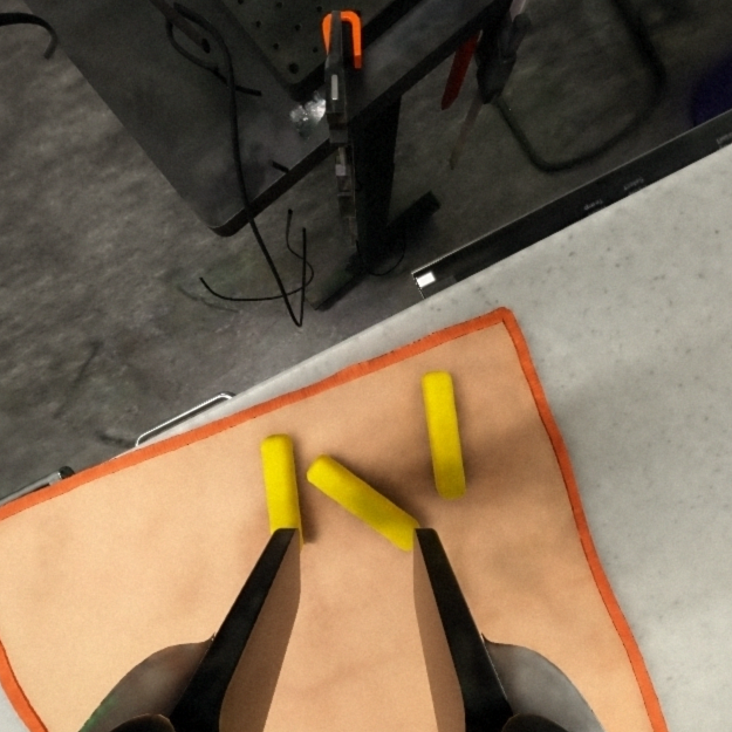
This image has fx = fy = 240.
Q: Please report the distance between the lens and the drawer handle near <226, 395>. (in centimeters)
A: About 21.9 centimeters from the camera.
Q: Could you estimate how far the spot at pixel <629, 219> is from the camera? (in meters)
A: Depth: 0.102 meters.
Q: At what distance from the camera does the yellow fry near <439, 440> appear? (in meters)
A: It's about 0.095 meters away.
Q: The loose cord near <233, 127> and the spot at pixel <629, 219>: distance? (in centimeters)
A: About 27.2 centimeters, straight-line.
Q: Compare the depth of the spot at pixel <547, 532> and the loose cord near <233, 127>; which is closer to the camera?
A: That's the spot at pixel <547, 532>.
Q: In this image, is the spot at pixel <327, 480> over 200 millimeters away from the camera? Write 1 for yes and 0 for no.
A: 0
